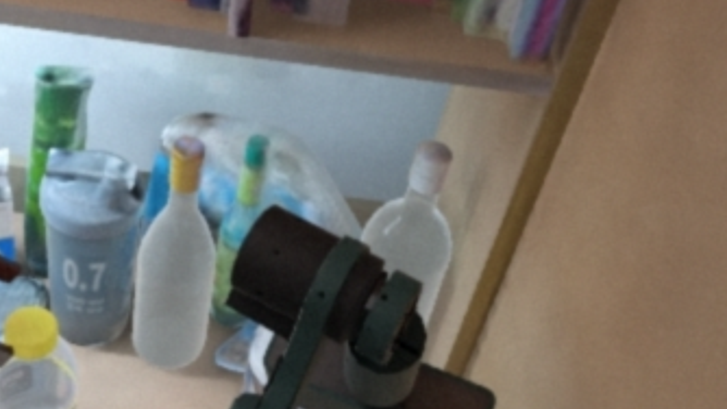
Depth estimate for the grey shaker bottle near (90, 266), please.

102.5 cm.

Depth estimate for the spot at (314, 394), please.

75.6 cm.

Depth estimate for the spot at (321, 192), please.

106.7 cm.

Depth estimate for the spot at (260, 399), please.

62.8 cm.

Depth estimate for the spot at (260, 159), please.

101.6 cm.

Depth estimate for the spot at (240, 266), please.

61.4 cm.

